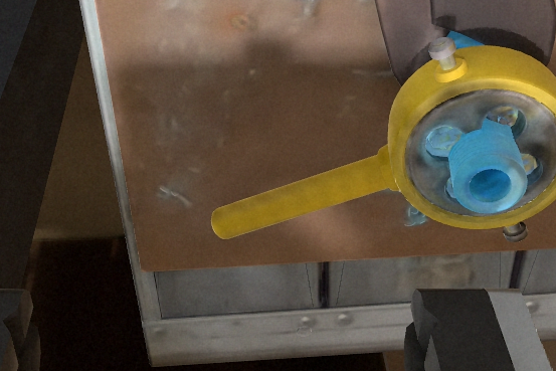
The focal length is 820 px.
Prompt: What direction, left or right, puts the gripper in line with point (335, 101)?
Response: right

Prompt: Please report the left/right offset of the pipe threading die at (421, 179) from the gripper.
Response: About 6.2 cm to the right.

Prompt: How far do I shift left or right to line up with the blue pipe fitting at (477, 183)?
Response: Best guess: 7.7 cm to the right.

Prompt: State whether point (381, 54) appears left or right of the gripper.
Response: Right, judging by the image.

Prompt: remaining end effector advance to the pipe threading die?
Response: 12.0 cm or so.

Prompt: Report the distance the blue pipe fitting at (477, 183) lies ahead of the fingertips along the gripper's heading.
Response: Around 11.2 cm forward.

